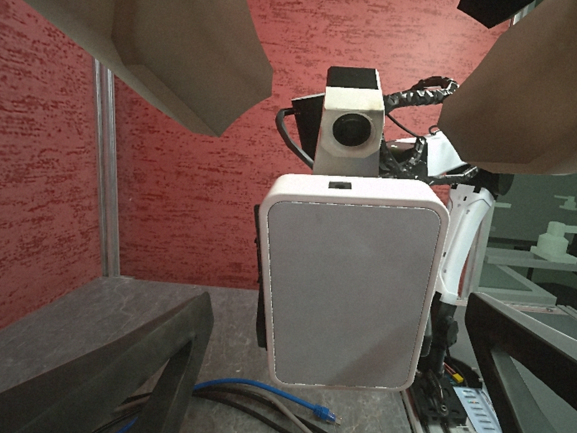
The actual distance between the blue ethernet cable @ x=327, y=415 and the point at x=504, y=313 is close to 0.410 m.
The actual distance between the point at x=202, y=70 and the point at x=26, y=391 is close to 0.069 m.
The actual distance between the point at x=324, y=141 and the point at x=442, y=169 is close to 0.265 m.
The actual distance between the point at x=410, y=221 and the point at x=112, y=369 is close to 0.088 m.
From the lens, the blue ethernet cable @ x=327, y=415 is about 0.400 m away.
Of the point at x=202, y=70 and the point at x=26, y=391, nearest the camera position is the point at x=202, y=70.
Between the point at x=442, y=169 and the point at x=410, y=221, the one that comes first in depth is the point at x=410, y=221.
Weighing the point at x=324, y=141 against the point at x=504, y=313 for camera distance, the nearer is the point at x=504, y=313.
